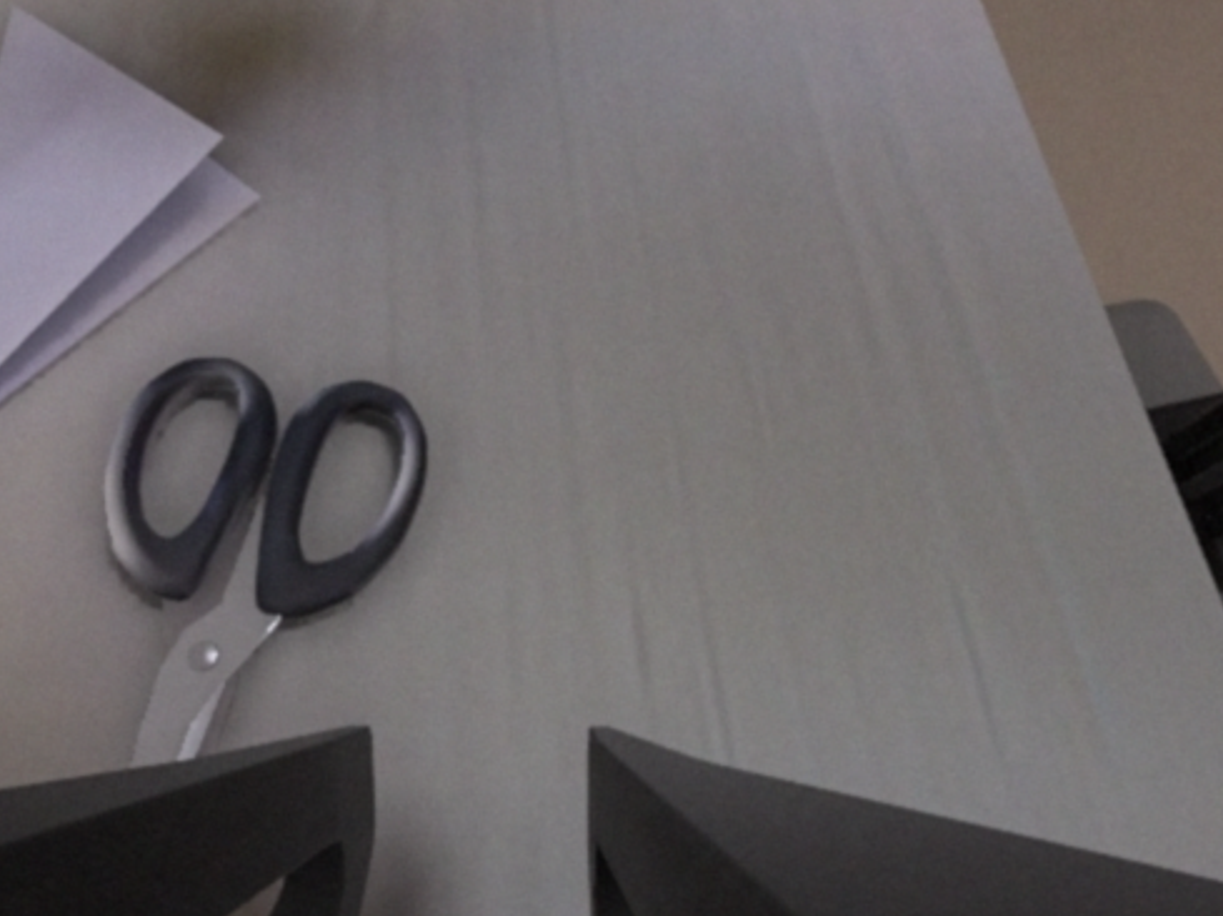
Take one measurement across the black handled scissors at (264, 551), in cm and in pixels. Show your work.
Real span: about 5.3 cm
Edge pixels: (125, 567), (407, 536)
Apparent span = sqrt((407 - 125)^2 + (567 - 536)^2) = 284 px
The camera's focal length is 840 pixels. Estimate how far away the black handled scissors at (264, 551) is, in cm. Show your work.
Depth = focal length * real span / apparent span = 840 * 5.3 / 284 = 15.7 cm
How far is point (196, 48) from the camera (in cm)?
22.7
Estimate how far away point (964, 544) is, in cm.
17.1
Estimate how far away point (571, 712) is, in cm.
15.8
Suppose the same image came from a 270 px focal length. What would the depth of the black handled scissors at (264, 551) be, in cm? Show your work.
Depth = focal length * real span / apparent span = 270 * 5.3 / 284 = 5.0 cm
